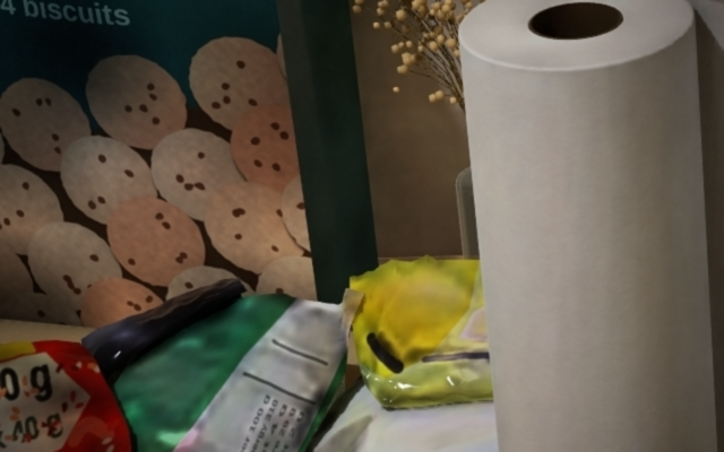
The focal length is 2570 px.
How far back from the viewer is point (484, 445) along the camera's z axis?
50.79 inches

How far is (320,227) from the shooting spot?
56.78 inches

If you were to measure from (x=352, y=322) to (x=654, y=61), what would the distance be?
1.048ft

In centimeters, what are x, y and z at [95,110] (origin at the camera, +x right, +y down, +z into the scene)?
(-15.0, -6.5, 144.6)

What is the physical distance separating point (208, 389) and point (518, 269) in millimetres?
251

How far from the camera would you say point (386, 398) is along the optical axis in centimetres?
131.6

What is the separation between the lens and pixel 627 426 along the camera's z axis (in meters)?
1.15

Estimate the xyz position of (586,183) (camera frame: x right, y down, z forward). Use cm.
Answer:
(9.6, -1.8, 109.8)

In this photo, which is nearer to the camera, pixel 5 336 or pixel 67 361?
pixel 67 361

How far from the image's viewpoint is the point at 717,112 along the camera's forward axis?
1.15 m

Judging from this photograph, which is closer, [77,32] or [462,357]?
[462,357]

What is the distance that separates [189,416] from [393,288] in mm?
139

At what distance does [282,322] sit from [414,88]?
227 millimetres

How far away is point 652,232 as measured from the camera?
111.5 centimetres

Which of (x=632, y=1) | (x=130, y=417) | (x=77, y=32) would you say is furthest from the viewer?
(x=77, y=32)

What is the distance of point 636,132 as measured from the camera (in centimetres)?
109.1

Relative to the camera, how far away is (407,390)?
1.31 meters

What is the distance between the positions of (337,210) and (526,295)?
0.34 meters

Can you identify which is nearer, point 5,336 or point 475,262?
point 475,262

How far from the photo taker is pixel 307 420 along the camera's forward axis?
4.309 ft

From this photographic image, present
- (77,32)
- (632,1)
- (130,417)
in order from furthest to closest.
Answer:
(77,32)
(130,417)
(632,1)

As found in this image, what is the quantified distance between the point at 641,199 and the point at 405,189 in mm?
472

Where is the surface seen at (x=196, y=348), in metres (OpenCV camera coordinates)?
(-0.088, 0.065, 1.362)
